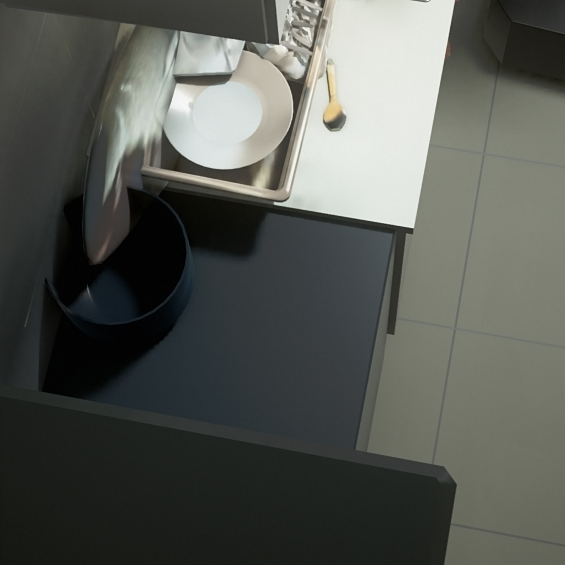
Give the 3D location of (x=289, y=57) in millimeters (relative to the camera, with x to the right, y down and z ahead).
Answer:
(12, -388, 2384)

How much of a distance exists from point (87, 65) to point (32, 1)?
49.5 cm

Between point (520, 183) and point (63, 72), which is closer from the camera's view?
point (63, 72)

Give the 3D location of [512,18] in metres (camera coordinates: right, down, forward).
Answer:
(0.529, -0.608, 3.190)

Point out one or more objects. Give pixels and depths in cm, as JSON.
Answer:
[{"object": "dark pan", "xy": [158, 248], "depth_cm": 239.2}, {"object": "wooden spoon", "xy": [337, 120], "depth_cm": 243.9}, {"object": "white plate", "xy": [200, 120], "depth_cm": 237.6}]

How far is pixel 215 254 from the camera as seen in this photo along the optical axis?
2394 mm

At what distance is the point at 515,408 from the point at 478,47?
925mm

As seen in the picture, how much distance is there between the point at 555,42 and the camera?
3.216 metres

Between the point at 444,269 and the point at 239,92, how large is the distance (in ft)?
3.388

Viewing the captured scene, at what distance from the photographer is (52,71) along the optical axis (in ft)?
6.813

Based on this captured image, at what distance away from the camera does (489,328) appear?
3216 millimetres

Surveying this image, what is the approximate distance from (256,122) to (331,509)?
1.168 m

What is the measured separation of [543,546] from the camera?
304.8cm

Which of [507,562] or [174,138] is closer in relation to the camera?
[174,138]

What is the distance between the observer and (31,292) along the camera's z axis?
7.107 ft

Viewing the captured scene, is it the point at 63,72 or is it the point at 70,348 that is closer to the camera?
the point at 63,72

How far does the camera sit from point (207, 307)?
7.755ft

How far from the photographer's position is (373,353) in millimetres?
2366
